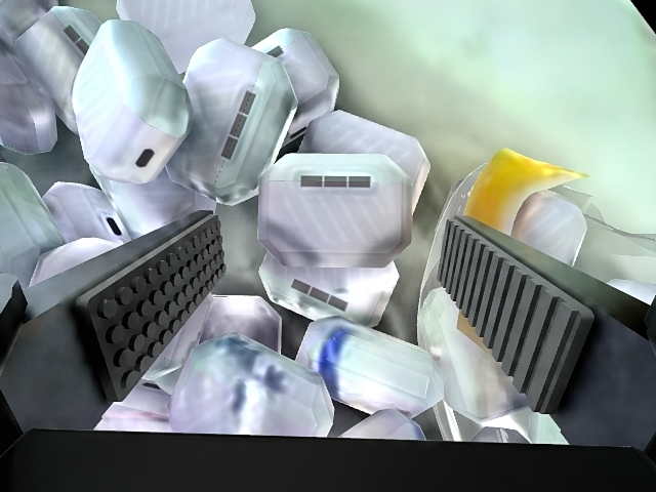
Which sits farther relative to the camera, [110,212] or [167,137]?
[110,212]

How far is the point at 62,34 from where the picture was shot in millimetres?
127

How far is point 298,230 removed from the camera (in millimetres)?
103

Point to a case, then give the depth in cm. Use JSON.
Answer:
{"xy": [313, 230], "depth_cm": 10.3}

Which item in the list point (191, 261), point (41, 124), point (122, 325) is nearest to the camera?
point (122, 325)

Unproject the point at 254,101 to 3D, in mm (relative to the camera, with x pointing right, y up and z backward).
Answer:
(-26, 52, -103)

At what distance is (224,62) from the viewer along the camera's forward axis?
10.3 cm

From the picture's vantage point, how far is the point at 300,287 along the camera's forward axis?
122 mm

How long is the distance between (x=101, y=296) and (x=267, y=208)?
0.207ft

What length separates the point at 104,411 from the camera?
51mm

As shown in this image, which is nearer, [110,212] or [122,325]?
[122,325]

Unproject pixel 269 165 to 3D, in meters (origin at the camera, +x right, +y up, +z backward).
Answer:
(-0.023, 0.032, -0.114)

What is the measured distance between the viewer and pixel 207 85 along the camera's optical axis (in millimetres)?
105

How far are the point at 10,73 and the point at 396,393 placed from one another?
0.638 ft

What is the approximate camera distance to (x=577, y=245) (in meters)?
0.119

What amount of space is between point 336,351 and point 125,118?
10.1 cm

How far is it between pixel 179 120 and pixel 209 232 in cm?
3.9

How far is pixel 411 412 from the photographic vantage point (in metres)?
0.113
